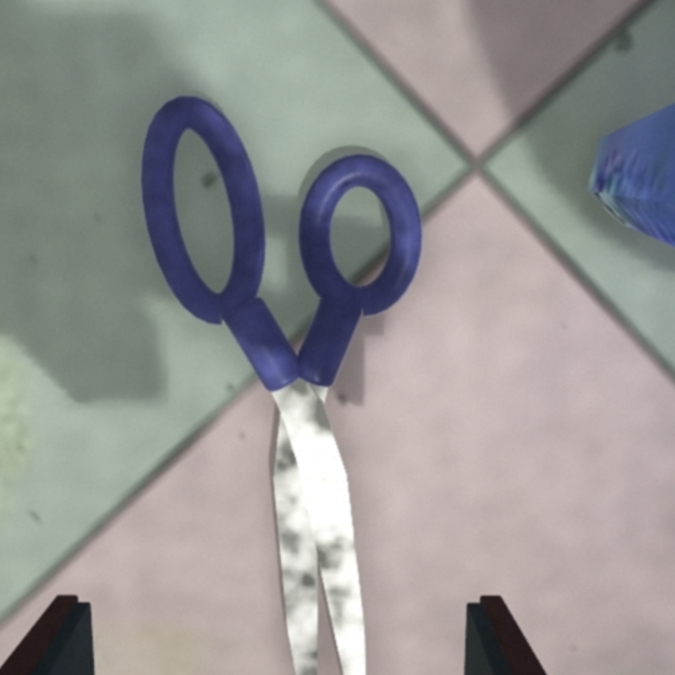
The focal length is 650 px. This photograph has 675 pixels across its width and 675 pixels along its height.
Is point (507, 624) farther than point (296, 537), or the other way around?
point (296, 537)

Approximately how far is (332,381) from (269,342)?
23 millimetres

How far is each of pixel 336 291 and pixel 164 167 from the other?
0.063 m

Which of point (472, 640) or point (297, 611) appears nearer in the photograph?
point (472, 640)

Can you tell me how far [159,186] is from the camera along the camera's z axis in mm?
189

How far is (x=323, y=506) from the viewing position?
210 millimetres

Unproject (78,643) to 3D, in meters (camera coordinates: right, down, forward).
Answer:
(-0.050, 0.059, 0.128)

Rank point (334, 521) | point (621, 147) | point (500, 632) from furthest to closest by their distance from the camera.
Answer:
point (334, 521)
point (621, 147)
point (500, 632)

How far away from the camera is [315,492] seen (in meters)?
0.209

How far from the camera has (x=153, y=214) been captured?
0.623ft

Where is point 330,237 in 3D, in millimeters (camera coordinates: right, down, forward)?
(-2, -30, 197)

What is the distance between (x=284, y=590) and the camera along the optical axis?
8.60 inches

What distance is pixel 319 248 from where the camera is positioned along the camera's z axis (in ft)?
0.634

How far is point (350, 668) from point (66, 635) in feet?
0.404

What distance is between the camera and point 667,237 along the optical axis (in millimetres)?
172

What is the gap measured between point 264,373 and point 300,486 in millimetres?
40

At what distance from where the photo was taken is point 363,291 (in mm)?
197
